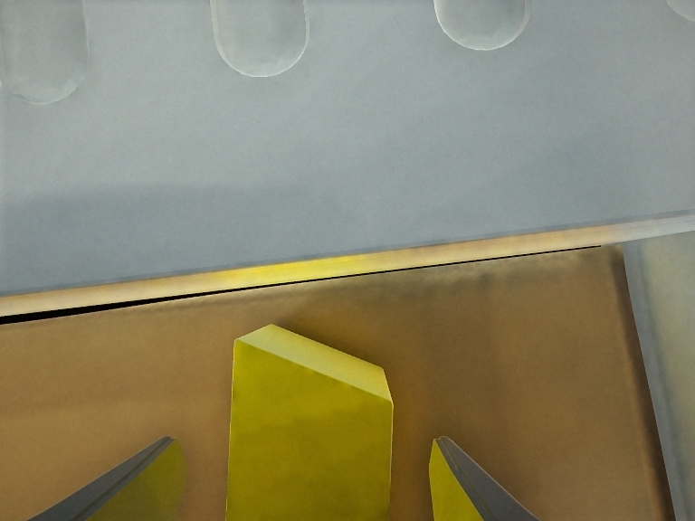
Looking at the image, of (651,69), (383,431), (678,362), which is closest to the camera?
(651,69)

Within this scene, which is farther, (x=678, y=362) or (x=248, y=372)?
(x=678, y=362)

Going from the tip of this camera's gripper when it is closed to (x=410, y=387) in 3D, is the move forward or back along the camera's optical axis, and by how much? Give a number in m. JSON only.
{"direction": "forward", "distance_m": 0.022}

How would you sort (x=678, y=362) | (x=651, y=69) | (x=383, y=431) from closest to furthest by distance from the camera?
(x=651, y=69), (x=383, y=431), (x=678, y=362)

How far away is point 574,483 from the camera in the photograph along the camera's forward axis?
0.132 metres

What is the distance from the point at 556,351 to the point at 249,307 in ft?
0.236

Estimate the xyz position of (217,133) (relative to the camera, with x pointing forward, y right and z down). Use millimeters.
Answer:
(49, -11, -10)

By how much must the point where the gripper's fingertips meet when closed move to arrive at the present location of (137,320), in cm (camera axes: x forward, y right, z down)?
(2.9, -4.3, -2.2)

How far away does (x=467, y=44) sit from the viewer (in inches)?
1.97

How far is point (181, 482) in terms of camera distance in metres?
0.115

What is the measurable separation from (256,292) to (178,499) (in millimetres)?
49

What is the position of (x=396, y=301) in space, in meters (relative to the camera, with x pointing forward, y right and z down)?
(0.140, 0.012, 0.010)

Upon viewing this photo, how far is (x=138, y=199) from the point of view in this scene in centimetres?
4.9

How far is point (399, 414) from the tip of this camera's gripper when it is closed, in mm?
29

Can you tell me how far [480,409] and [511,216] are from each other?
9.8 cm

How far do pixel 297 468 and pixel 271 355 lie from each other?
19 millimetres

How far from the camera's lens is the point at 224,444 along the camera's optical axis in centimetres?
13.9

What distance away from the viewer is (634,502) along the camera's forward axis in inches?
5.06

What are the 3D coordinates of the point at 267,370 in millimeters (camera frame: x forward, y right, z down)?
(99, -13, 18)

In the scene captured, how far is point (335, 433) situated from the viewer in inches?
3.88

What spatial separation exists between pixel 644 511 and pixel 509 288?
55 millimetres

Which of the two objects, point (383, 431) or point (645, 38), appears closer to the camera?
point (645, 38)

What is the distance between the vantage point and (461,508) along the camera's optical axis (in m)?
0.087

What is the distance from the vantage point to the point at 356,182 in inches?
1.91

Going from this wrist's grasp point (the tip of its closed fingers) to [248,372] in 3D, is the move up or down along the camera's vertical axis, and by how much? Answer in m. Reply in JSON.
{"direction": "up", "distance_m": 0.018}

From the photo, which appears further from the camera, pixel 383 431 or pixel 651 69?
pixel 383 431
